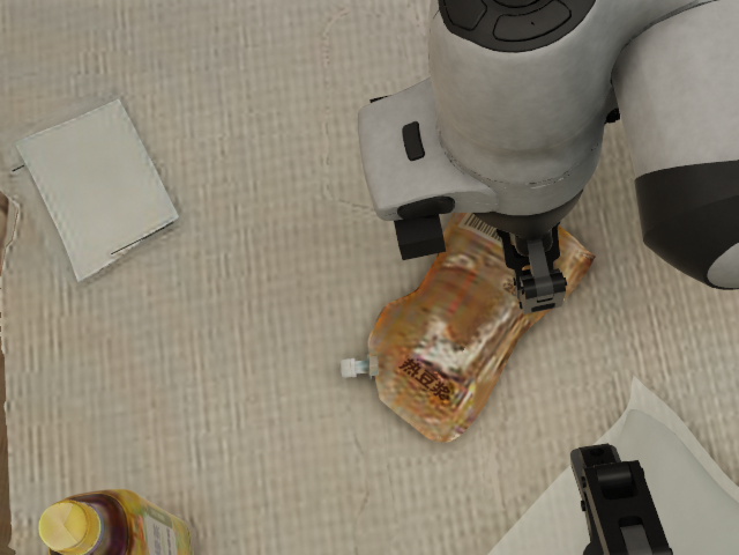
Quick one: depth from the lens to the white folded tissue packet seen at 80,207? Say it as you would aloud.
One thousand thirty-three millimetres
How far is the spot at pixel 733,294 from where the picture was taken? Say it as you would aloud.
Nine hundred fifty-six millimetres
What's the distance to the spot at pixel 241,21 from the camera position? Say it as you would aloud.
One thousand seventy-eight millimetres
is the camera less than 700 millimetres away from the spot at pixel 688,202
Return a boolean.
True
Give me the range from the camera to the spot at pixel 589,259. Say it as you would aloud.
Nine hundred sixty-nine millimetres
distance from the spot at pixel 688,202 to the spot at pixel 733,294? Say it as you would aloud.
Four hundred twenty-seven millimetres
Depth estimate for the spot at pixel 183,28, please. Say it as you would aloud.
One thousand eighty-two millimetres
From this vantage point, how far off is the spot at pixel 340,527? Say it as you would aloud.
Nine hundred thirty-four millimetres
